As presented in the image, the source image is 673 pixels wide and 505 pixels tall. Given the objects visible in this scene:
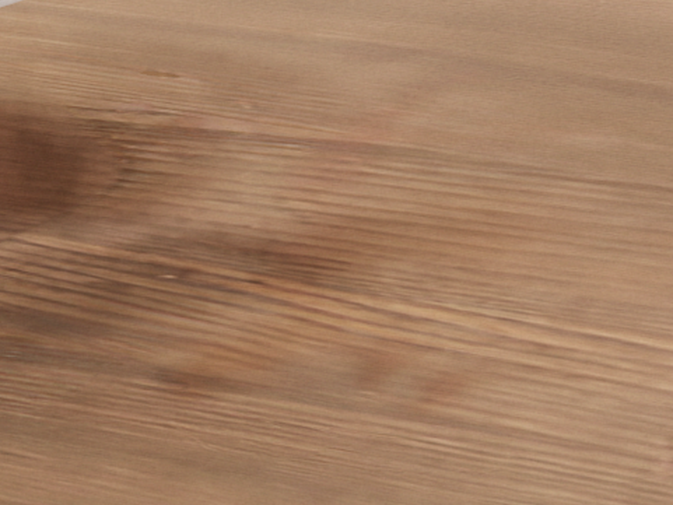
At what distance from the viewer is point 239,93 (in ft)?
3.889

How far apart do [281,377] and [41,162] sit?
206 millimetres

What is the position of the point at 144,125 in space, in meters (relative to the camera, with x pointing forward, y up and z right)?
(1.155, 0.041, -0.061)

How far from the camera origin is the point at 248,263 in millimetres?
1025

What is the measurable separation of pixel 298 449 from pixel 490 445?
47 mm

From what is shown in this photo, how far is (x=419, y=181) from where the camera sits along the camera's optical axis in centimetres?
109.1

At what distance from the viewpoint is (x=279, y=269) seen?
1.020 metres

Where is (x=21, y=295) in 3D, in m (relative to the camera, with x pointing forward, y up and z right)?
(1.006, -0.012, -0.087)

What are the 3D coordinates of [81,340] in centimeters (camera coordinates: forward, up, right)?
(97.1, -2.4, -6.8)

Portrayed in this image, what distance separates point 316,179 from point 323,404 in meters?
0.185

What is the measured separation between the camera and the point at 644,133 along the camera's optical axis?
3.702ft

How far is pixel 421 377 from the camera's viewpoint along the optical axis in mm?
937

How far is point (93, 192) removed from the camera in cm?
109.2

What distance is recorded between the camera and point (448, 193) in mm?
1079

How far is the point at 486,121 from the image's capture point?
3.762 feet
